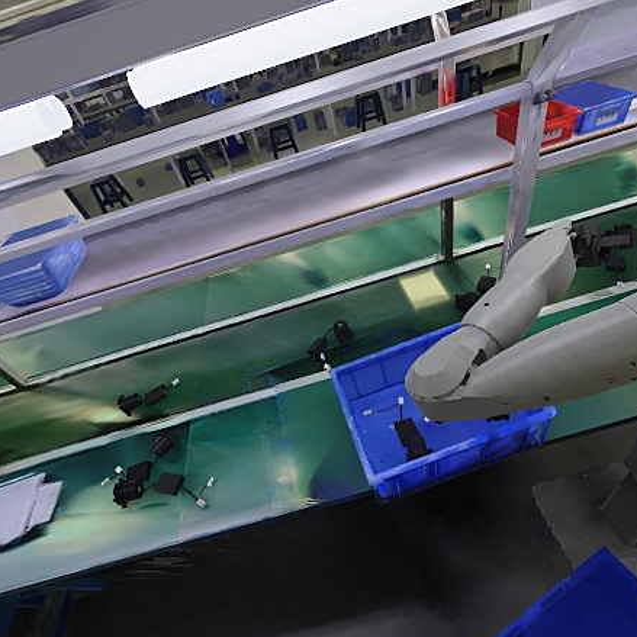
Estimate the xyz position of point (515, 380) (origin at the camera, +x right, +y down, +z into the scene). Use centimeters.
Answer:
(29.6, 9.8, 53.7)

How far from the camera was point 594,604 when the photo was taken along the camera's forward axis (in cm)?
88.7

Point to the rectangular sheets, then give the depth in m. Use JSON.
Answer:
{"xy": [9, 520], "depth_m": 1.182}

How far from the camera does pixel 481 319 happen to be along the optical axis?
2.152ft

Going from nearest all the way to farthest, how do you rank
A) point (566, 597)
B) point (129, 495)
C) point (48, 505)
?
point (566, 597) → point (129, 495) → point (48, 505)

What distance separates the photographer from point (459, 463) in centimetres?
92.0

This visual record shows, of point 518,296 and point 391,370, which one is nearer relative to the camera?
point 518,296

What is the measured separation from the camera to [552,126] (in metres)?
0.89

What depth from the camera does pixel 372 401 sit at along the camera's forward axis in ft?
3.84

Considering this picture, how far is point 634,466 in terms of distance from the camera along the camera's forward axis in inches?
39.03

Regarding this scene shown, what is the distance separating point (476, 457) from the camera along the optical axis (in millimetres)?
925

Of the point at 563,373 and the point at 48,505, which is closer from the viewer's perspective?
the point at 563,373

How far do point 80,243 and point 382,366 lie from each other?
3.236ft

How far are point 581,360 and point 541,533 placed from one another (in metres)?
1.22

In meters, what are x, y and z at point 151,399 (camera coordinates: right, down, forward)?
(-0.633, 0.324, 1.403)

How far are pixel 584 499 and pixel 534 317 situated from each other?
1059 mm

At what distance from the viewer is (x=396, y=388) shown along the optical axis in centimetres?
118.1

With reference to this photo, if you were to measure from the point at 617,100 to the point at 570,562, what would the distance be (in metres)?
1.36
